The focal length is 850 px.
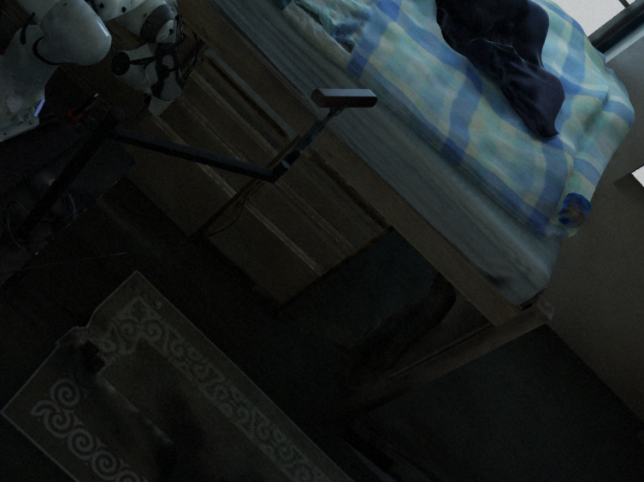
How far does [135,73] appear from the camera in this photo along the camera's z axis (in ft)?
8.086

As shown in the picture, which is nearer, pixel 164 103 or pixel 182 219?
pixel 164 103

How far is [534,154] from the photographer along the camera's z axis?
8.893ft

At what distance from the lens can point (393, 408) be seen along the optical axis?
3.416 m

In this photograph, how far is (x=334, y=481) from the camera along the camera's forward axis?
3.054 m

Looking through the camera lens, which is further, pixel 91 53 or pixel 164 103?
pixel 164 103

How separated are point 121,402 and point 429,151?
1.240 metres

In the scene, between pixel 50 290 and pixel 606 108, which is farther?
pixel 606 108

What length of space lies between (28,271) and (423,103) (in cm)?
130.2

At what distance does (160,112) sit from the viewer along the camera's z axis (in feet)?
8.526

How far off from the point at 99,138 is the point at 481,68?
4.998ft

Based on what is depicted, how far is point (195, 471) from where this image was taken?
2.733m

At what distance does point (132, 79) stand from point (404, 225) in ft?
2.998

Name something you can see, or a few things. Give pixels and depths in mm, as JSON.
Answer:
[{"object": "dark clothes", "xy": [505, 22], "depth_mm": 2791}]

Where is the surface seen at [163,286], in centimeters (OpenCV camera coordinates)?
(-55.9, 16.2, 300.6)

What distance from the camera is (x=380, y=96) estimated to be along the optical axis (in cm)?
241.2

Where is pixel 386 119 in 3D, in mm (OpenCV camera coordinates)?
(182, -346, 2421)

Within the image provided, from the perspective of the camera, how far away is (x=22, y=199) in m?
1.992
